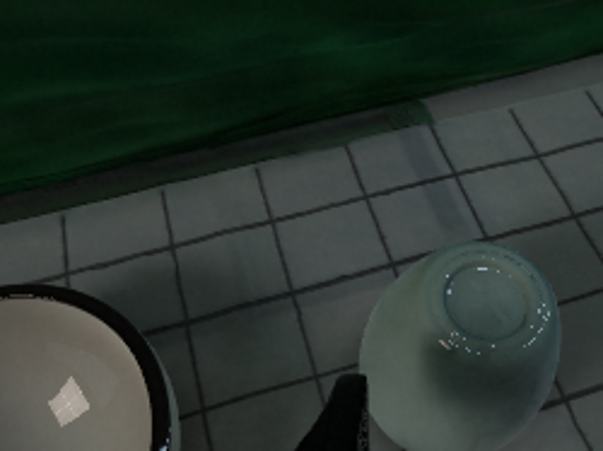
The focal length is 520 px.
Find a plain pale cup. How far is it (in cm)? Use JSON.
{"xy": [457, 353], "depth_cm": 14.2}
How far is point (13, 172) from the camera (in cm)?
24.3
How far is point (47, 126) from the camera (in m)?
0.242
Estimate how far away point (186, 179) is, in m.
0.258
